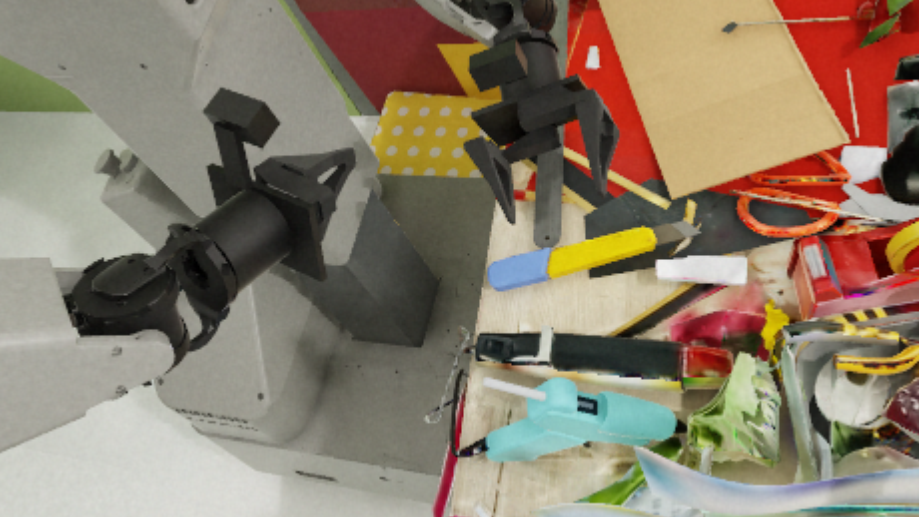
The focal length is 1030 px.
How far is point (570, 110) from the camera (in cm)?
88.3
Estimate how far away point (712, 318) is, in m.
0.908
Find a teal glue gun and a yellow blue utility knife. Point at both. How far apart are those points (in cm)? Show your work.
Teal glue gun: pixel (620, 422), depth ≈ 81.6 cm
Yellow blue utility knife: pixel (542, 262), depth ≈ 97.9 cm
Gap in the image plane ≈ 12.2 cm
Depth gap = 97.9 - 81.6 = 16.3 cm
Total distance = sqrt(gap in the image plane^2 + depth gap^2) = sqrt(12.2^2 + 16.3^2) = 20.4 cm
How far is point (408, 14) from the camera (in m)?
1.763
